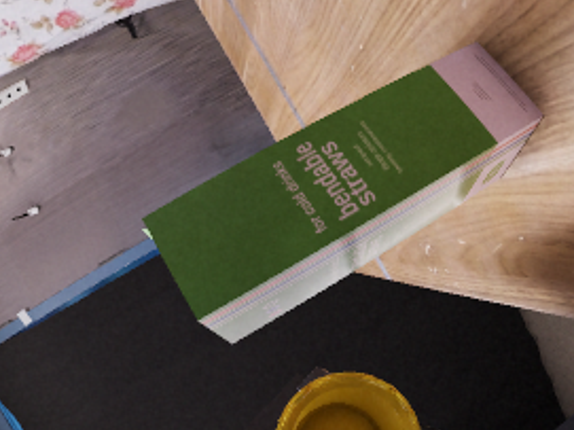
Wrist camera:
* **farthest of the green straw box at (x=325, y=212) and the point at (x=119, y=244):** The point at (x=119, y=244).
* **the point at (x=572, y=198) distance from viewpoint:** 239 mm.
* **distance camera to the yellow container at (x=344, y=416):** 205 mm.
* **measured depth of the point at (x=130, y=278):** 1928 mm.
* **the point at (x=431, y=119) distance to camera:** 229 mm.
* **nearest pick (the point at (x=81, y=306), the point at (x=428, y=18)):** The point at (x=428, y=18).
